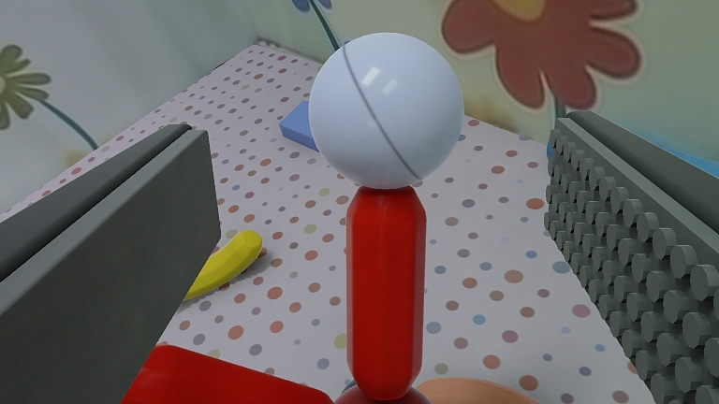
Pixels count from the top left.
- Given pixel x=268, y=132 and pixel x=430, y=89, return the one closer to the camera.
- Pixel x=430, y=89.
- Given pixel x=192, y=262 and pixel x=700, y=230, return the one closer to the camera.
- Pixel x=700, y=230.
- Given pixel x=382, y=85 and pixel x=94, y=305, return the one closer to the camera.
- Pixel x=94, y=305.
- i need the depth for pixel x=233, y=303
Roughly is fine.
- 35 centimetres.
